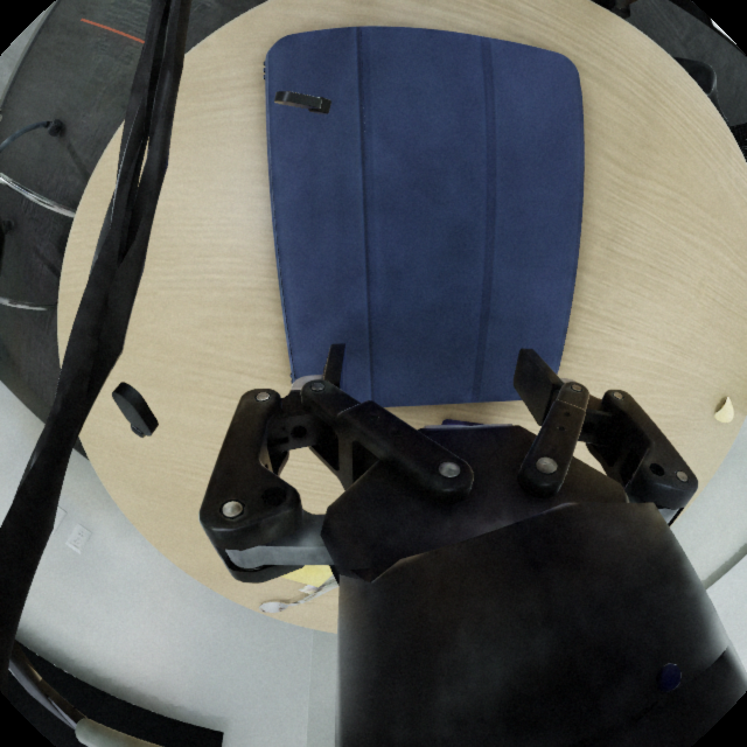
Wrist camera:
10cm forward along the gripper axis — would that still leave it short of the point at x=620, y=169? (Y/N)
N
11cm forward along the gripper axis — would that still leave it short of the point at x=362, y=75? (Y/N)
N
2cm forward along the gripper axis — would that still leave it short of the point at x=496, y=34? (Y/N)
Y
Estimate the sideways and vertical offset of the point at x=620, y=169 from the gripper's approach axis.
right by 14.8cm; up by 12.1cm
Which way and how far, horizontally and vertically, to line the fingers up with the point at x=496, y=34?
right by 4.9cm; up by 20.1cm
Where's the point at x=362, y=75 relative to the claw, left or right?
left
